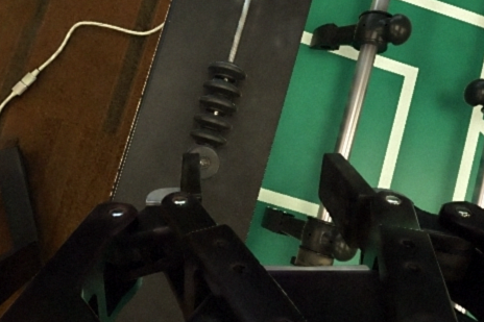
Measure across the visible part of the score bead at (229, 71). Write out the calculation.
True span ≈ 3.1 cm
Opposite edges: (207, 65), (246, 76)
Span in pixels = √((246 − 207)² + (76 − 65)²) = 41 px
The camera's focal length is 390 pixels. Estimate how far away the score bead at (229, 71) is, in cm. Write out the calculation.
Distance from the camera = focal length × true span ÷ span in pixels = 390 × 3.1 ÷ 41 = 29.5 cm
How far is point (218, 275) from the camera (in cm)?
8.4
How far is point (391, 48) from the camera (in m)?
0.469
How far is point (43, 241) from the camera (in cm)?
111.9
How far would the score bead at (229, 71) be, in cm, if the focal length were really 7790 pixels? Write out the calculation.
Distance from the camera = focal length × true span ÷ span in pixels = 7790 × 3.1 ÷ 41 = 589.0 cm
